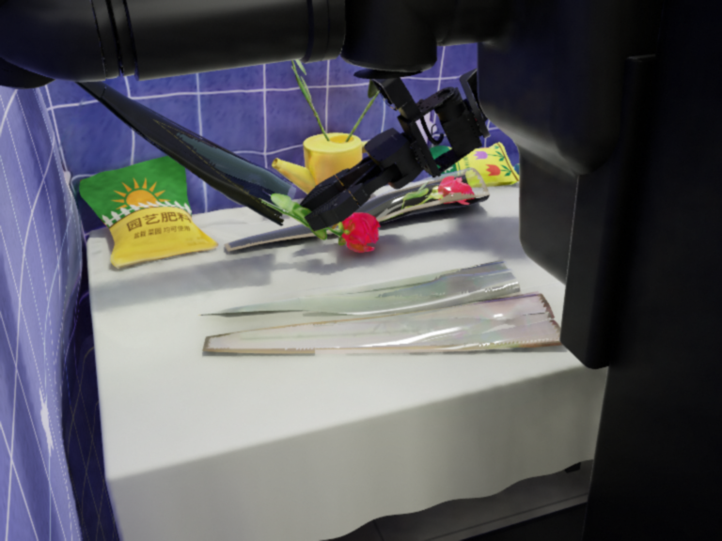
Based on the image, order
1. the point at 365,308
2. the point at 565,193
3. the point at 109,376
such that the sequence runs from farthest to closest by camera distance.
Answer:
the point at 365,308 > the point at 109,376 > the point at 565,193

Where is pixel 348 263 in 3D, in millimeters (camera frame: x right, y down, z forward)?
(-19, -11, 1183)

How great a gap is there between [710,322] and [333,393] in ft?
1.44

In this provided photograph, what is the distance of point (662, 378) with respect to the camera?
668 mm

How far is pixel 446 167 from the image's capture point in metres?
1.17

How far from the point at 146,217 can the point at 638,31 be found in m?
0.85

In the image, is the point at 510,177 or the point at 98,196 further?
the point at 510,177

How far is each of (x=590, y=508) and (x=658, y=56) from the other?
46.4cm

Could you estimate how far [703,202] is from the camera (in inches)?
22.99

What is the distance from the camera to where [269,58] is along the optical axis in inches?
25.27

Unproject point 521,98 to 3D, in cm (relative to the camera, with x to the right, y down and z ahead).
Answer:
(14.1, -15.2, 69.8)

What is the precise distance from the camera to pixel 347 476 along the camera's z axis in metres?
0.89

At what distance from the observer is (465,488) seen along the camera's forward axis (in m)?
0.96

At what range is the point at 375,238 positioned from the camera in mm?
1194

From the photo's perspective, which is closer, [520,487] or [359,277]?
[359,277]

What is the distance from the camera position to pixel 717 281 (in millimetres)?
585

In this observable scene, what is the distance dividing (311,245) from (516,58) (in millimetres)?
604

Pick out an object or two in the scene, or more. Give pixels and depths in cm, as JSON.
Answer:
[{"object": "translucent bouquet sleeve", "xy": [404, 292], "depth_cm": 107.8}, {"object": "black bouquet sleeve", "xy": [214, 162], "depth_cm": 107.3}]
